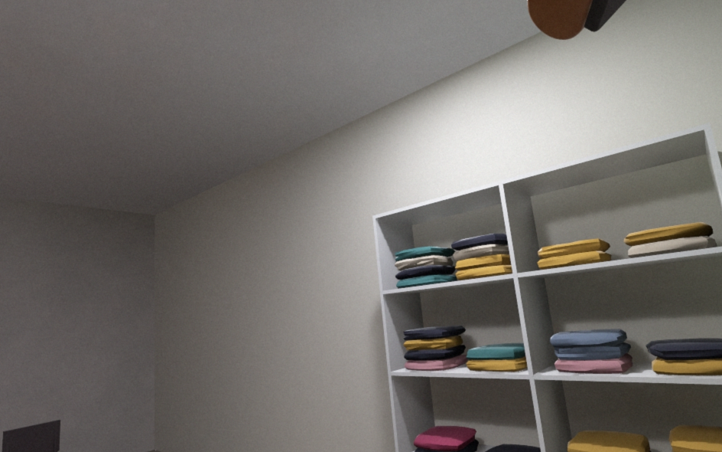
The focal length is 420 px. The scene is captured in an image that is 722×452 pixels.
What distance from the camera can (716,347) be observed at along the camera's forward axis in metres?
1.523

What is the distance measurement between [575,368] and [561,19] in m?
2.010

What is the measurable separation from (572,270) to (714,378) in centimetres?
58.8

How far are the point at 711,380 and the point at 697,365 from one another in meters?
0.065

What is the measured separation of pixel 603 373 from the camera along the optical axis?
1.731 m

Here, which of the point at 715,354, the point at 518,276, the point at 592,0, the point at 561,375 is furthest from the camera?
the point at 518,276

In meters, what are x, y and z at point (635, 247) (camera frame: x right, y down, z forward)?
(1.128, 0.088, 1.716)

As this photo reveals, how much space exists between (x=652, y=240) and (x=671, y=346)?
16.09 inches

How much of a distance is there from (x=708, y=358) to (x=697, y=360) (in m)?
0.034

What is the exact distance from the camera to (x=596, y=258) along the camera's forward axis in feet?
5.857

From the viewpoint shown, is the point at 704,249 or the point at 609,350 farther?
the point at 609,350

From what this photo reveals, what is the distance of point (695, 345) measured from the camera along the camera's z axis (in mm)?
1568

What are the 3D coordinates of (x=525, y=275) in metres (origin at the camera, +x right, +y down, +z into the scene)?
(0.768, 0.230, 1.931)

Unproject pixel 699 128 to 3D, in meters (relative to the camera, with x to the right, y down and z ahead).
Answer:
(1.273, -0.363, 1.580)

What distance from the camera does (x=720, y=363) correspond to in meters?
1.501

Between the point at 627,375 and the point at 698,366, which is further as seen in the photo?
the point at 627,375

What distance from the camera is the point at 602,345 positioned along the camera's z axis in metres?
1.747

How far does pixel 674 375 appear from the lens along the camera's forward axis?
62.35 inches

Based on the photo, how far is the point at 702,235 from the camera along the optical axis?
5.336 ft

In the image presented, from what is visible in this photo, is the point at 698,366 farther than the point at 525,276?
No

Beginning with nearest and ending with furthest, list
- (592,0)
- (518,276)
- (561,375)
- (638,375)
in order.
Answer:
1. (592,0)
2. (638,375)
3. (561,375)
4. (518,276)

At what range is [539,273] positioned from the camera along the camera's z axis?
189.3cm

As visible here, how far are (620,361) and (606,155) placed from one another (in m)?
0.853
